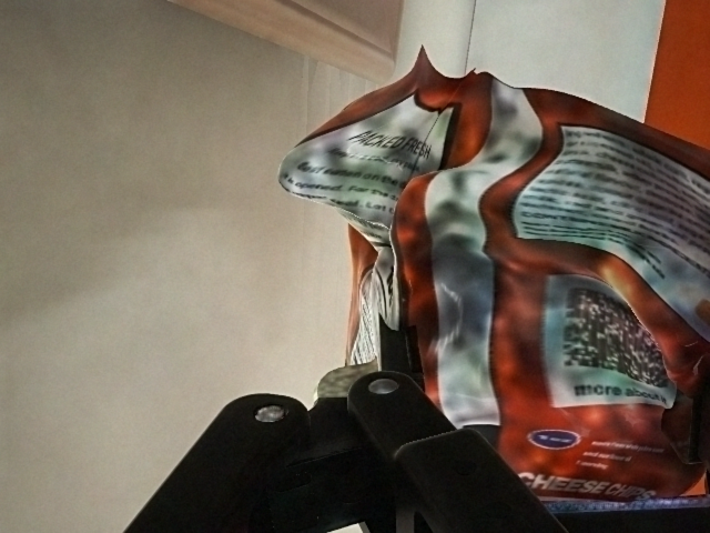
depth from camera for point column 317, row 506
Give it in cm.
11.9 centimeters
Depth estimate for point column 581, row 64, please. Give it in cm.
42.3 centimeters
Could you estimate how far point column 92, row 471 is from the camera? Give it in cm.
19.1 centimeters
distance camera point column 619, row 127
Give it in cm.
11.7 centimeters
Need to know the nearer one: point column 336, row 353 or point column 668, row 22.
point column 336, row 353
